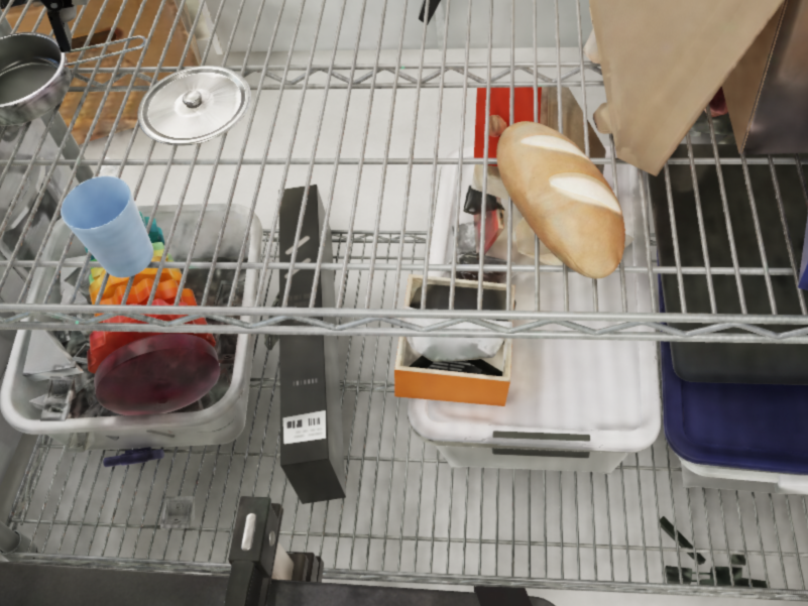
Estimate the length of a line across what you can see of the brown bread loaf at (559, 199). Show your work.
Real size ≈ 6.2 cm
Endpoints: (528, 224), (599, 169)
Size in the image = √((599 − 528)² + (224 − 169)²) = 90 px
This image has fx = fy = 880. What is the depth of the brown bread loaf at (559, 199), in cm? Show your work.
Depth = focal length × real size / size in the image = 880 × 6.2 / 90 = 60.6 cm
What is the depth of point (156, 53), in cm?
170.5
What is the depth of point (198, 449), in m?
1.356
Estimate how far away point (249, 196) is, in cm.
167.0
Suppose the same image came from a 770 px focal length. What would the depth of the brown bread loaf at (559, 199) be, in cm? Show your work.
Depth = focal length × real size / size in the image = 770 × 6.2 / 90 = 53.0 cm
